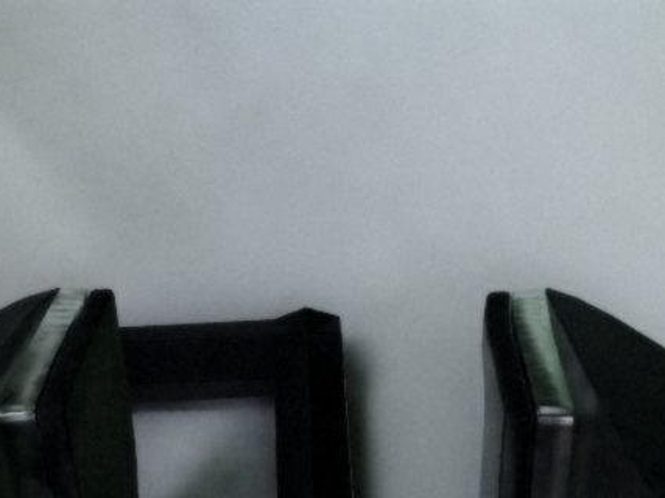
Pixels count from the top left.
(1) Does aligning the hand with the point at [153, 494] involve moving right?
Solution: no
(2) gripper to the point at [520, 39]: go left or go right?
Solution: right
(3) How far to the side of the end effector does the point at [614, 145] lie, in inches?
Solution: right by 1.7 in
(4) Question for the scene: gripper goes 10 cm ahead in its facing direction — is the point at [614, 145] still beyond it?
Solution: no
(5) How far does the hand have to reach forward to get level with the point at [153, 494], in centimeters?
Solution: 0.9 cm
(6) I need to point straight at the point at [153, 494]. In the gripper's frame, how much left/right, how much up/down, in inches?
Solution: left by 0.7 in, then down by 0.7 in
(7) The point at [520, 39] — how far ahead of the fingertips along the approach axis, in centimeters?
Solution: 7.5 cm
